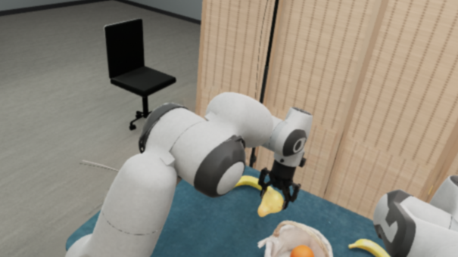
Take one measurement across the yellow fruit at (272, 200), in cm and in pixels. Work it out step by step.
Physical size ≈ 8.0 cm
Edges: (267, 214), (277, 191)
Size in the image = √((277 - 267)² + (214 - 191)²) = 25 px
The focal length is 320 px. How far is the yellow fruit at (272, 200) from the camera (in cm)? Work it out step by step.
Depth = focal length × physical size / size in the image = 320 × 8.0 / 25 = 102.4 cm
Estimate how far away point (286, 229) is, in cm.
105.0
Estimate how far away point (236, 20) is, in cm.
187.1
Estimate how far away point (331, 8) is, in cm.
161.8
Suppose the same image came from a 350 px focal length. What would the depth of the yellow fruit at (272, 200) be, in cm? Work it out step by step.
Depth = focal length × physical size / size in the image = 350 × 8.0 / 25 = 112.0 cm
